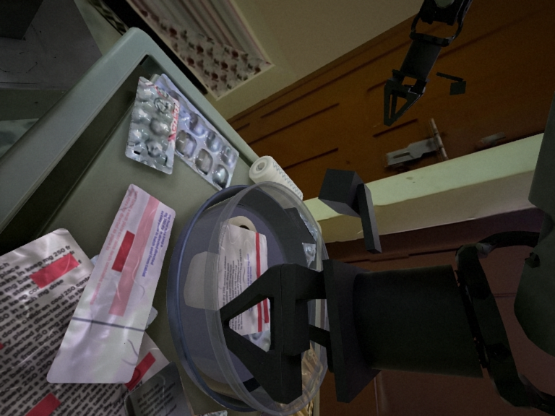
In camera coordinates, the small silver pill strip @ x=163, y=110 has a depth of 0.216 m.
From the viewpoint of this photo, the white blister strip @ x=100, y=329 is 0.134 m away.
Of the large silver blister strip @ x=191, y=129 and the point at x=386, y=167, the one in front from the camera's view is the large silver blister strip @ x=191, y=129.
